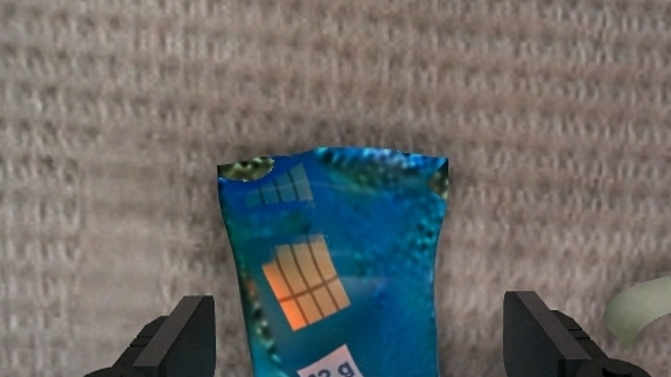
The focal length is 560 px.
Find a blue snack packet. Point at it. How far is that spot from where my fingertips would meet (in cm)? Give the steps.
Where the fingertips would meet: at (359, 325), depth ≈ 14.7 cm
Blue snack packet: at (324, 209), depth ≈ 15.7 cm
Ahead = object depth - fingertip depth = 15.7 - 14.7 = 1.0 cm
Right of the fingertips ≈ -1.0 cm
Down from the fingertips ≈ -2.9 cm
Total distance = √(ahead² + right² + down²) = √(1.0² + (-1.0)² + (-2.9)²) = 3.2 cm
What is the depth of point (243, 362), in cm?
17.4
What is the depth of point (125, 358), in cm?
11.7
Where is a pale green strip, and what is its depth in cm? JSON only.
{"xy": [632, 321], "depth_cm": 16.0}
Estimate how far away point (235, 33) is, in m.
0.167
